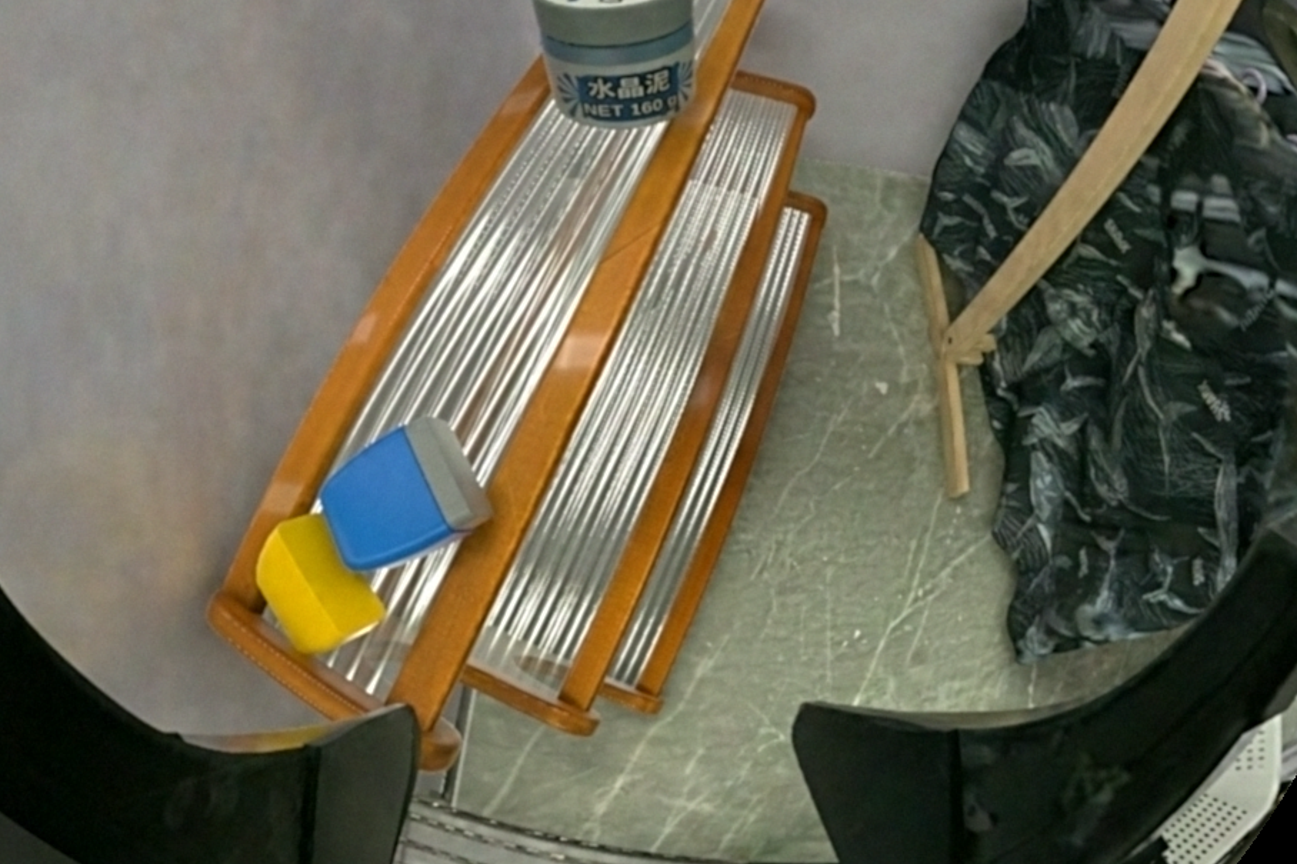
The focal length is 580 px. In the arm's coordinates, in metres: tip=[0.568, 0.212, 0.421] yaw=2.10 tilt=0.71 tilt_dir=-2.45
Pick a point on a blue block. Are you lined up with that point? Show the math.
Blue block: at (412, 501)
Going straight down, the gripper lands at: (644, 630)
Gap right in the image ≈ -0.066 m
Gap up in the image ≈ 0.055 m
Image right, in the arm's axes = (cos(yaw), sin(yaw)) = (cos(2.10), sin(2.10)) = (-0.505, 0.863)
Image up, in the arm's axes = (-sin(yaw), cos(yaw)) = (-0.863, -0.505)
Move = gap right × image right + gap up × image up = -0.066 × (-0.505, 0.863) + 0.055 × (-0.863, -0.505) = (-0.014, -0.085) m
New position = tip + move = (0.568, 0.212) + (-0.014, -0.085) = (0.554, 0.127) m
Length of the move = √((-0.014)² + (-0.085)²) = 0.086 m
Lined up (within 0.02 m)? 0.086 ≥ 0.02, so no
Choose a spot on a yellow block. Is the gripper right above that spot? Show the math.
Yellow block: at (304, 553)
Going straight down, the gripper lands at: (644, 630)
Gap right in the image ≈ -0.106 m
Gap up in the image ≈ 0.035 m
Image right, in the arm's axes = (cos(yaw), sin(yaw)) = (cos(2.10), sin(2.10)) = (-0.505, 0.863)
Image up, in the arm's axes = (-sin(yaw), cos(yaw)) = (-0.863, -0.505)
Move = gap right × image right + gap up × image up = -0.106 × (-0.505, 0.863) + 0.035 × (-0.863, -0.505) = (0.023, -0.109) m
New position = tip + move = (0.568, 0.212) + (0.023, -0.109) = (0.591, 0.103) m
Length of the move = √(0.023² + (-0.109)²) = 0.111 m
Lined up (within 0.02 m)? 0.111 ≥ 0.02, so no
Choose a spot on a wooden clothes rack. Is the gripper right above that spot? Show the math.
Wooden clothes rack: at (1079, 194)
Going straight down, the gripper lands at: (644, 630)
Gap right in the image ≈ 0.290 m
Gap up in the image ≈ 0.217 m
Image right, in the arm's axes = (cos(yaw), sin(yaw)) = (cos(2.10), sin(2.10)) = (-0.505, 0.863)
Image up, in the arm's axes = (-sin(yaw), cos(yaw)) = (-0.863, -0.505)
Move = gap right × image right + gap up × image up = 0.290 × (-0.505, 0.863) + 0.217 × (-0.863, -0.505) = (-0.334, 0.141) m
New position = tip + move = (0.568, 0.212) + (-0.334, 0.141) = (0.234, 0.353) m
Length of the move = √((-0.334)² + 0.141²) = 0.363 m
Lined up (within 0.02 m)? 0.363 ≥ 0.02, so no
